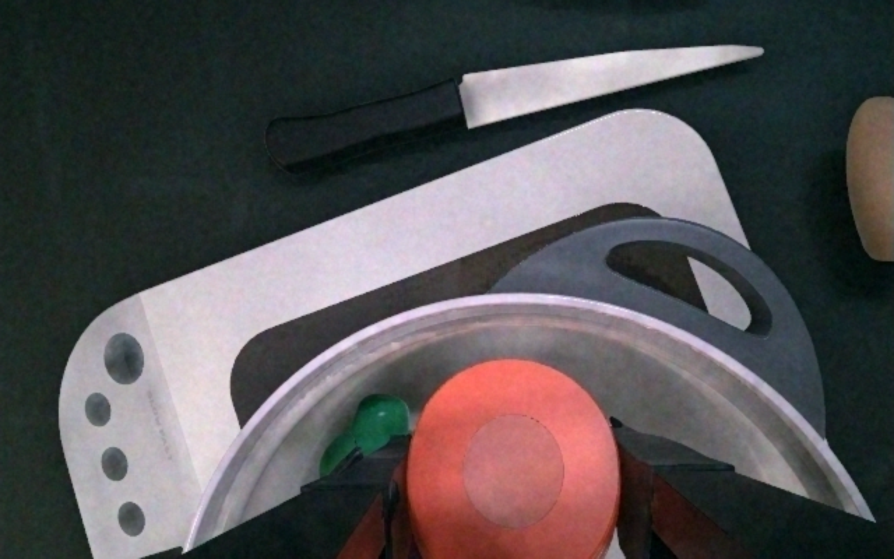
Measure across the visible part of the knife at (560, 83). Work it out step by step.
Real size ≈ 12.8 cm
Endpoints: (267, 150), (732, 44)
Apparent size = √((732 - 267)² + (150 - 44)²) = 477 px
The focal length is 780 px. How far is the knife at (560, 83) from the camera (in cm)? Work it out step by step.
Distance = focal length × real size / apparent size = 780 × 12.8 / 477 = 20.9 cm
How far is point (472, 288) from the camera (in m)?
0.186
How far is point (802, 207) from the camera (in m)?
0.210
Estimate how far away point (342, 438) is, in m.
0.164
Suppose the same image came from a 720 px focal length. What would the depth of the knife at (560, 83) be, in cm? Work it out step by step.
Distance = focal length × real size / apparent size = 720 × 12.8 / 477 = 19.3 cm
